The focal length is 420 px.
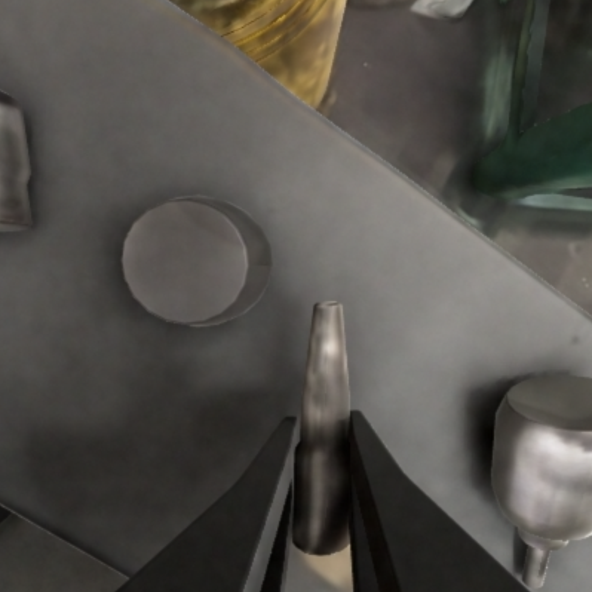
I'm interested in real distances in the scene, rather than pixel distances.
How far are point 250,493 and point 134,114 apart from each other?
4.61 inches

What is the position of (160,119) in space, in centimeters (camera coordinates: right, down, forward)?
(-4.1, -5.6, 13.5)

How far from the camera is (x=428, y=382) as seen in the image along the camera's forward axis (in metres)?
0.143

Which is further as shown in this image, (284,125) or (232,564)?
(284,125)

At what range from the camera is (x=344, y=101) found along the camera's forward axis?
0.633 meters

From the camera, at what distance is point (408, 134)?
0.632 meters

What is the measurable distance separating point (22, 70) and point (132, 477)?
0.136 m

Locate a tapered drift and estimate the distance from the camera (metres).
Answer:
(307, 536), 0.103 metres

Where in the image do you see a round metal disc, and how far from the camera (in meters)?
(193, 261), 0.124 meters

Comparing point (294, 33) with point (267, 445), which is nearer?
point (267, 445)

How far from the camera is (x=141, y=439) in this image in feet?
0.504

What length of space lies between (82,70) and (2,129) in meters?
0.030

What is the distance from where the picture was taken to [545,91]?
59.6 centimetres

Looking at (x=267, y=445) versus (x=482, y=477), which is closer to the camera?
(x=267, y=445)

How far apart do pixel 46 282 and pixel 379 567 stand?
133mm

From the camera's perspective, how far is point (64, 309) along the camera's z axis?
5.82 inches

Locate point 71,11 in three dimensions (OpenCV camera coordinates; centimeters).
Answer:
(-6.7, -8.7, 13.2)

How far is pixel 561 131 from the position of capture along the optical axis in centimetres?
41.1

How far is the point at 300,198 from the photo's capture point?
5.35 inches
